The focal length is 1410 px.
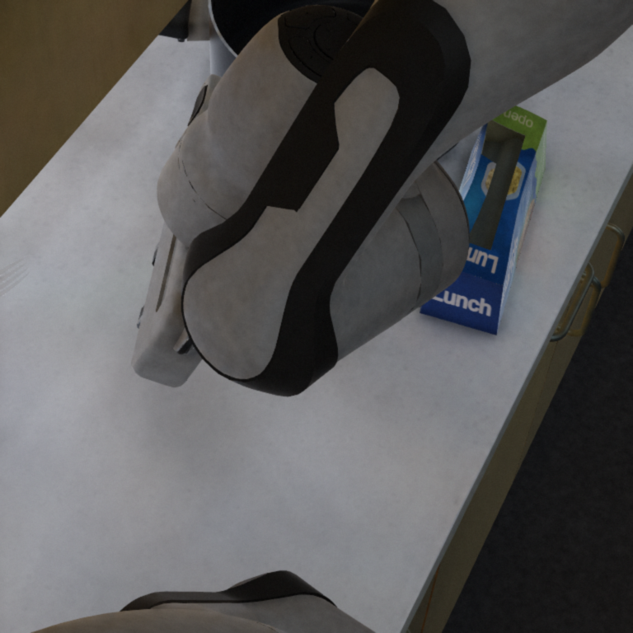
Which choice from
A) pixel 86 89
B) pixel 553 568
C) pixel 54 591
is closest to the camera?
pixel 86 89

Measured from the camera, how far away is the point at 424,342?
1.109m

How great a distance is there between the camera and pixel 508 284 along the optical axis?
1.115m

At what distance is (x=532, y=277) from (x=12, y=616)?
1.615 ft

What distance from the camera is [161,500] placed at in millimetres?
1012

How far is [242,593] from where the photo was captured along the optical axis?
67.1 cm

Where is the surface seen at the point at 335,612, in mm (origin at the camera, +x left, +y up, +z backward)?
(-9, -145, -690)

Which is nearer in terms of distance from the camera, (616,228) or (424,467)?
(424,467)

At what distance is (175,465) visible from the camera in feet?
3.381

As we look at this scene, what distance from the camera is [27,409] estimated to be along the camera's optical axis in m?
1.053

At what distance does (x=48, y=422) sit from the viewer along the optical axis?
104.7 cm

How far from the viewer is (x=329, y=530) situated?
1005 mm

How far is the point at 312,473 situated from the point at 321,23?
37.8 cm

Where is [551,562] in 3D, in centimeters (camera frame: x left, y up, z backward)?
(-32.8, -34.3, -196.4)

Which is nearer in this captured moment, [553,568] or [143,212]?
[143,212]

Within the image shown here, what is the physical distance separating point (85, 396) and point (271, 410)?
0.462 ft

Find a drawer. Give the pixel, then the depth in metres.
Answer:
(590, 269), 1.311 metres

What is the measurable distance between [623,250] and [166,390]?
140.2cm
